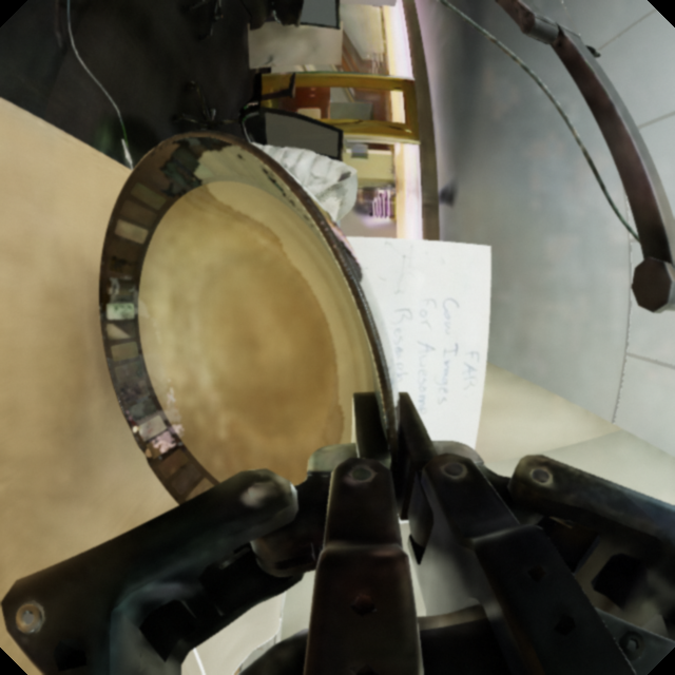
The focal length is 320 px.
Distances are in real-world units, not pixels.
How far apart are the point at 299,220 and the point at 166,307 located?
0.415 ft

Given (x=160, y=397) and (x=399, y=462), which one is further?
(x=160, y=397)

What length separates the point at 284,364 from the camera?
15.6 centimetres

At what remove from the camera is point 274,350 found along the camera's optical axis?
0.517 ft

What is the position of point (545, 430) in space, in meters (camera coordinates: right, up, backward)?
(1.081, -0.485, -1.343)

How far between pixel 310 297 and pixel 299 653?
12.4 centimetres

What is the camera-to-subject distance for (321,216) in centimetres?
6.6

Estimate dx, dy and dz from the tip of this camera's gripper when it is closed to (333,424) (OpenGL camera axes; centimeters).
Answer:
(-1.6, -1.2, -3.6)

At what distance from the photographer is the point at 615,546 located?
3.3 cm

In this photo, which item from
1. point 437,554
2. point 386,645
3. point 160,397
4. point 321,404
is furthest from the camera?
point 160,397

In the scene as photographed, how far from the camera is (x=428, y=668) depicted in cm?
2.1

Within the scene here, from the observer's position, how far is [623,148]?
11.2 centimetres

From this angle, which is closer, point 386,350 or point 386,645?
point 386,645

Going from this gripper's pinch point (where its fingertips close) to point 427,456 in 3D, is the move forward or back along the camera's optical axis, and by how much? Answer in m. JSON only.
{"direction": "back", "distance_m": 0.037}

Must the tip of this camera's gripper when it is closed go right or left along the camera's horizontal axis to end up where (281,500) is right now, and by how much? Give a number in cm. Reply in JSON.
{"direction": "left", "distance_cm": 2.4}

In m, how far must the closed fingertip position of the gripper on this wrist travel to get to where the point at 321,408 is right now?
0.05

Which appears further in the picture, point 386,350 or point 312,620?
point 386,350

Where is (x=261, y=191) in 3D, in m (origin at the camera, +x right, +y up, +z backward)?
(-0.028, 0.054, -0.106)

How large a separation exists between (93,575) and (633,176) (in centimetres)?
26.5

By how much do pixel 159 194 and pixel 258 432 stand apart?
0.14m

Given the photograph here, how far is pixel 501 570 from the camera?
0.03 metres

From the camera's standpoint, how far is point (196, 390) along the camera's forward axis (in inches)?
7.62

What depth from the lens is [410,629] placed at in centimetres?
2.3

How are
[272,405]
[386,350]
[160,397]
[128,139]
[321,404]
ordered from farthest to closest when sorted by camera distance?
[128,139] → [160,397] → [272,405] → [321,404] → [386,350]

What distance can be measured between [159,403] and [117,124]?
1624mm

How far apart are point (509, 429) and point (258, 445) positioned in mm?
1606

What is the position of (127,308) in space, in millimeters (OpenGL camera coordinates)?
(-136, 19, -172)
